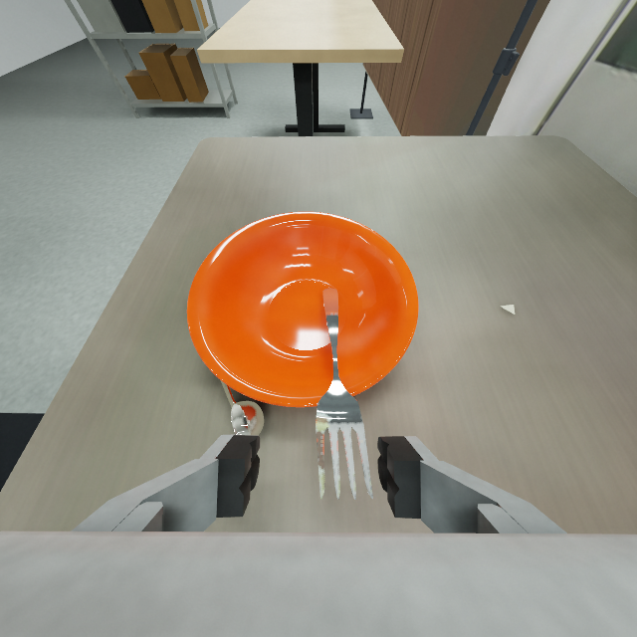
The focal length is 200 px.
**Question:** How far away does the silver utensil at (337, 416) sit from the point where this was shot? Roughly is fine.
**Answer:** 11 cm

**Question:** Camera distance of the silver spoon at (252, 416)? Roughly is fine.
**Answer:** 14 cm

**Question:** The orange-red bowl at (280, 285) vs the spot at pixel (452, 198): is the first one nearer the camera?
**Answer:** yes

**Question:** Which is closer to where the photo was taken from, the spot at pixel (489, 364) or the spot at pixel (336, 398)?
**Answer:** the spot at pixel (336, 398)

